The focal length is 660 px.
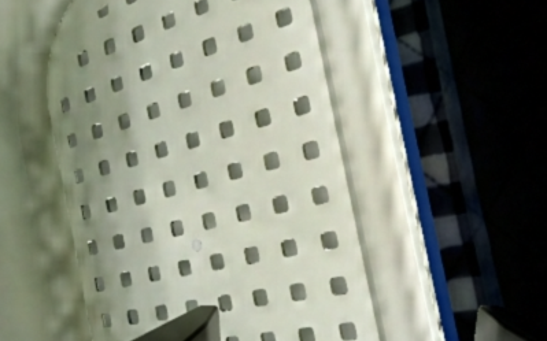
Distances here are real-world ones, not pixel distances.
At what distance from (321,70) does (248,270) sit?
0.255ft

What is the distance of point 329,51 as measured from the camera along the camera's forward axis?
8.91 inches

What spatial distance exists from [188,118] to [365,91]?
7.4cm

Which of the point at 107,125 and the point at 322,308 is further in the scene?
the point at 107,125

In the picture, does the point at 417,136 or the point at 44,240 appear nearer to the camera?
the point at 417,136

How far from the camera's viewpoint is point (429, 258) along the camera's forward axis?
15.7 centimetres

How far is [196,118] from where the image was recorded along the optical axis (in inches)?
10.07

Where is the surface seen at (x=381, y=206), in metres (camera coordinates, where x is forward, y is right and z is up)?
(0.217, 0.036, -0.012)

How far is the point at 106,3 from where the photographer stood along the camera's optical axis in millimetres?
279

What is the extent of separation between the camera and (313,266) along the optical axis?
230 mm

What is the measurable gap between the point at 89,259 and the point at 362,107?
142 mm

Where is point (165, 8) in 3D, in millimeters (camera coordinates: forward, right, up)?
(262, -42, 63)

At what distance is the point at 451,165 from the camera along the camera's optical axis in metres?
0.215

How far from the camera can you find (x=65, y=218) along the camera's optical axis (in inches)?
11.78

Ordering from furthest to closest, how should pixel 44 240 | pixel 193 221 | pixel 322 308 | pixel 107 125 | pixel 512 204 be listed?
pixel 44 240, pixel 107 125, pixel 193 221, pixel 322 308, pixel 512 204

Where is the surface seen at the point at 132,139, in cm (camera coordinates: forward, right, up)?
(27.4, -5.7, 1.3)

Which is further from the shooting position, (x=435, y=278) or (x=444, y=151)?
(x=444, y=151)

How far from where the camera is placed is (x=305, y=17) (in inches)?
9.02

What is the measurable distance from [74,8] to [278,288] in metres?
0.150

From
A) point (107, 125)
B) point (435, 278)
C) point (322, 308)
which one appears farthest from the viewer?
point (107, 125)

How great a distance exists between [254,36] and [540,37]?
0.320 feet

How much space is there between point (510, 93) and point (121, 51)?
0.155 metres

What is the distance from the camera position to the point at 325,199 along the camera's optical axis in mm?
229
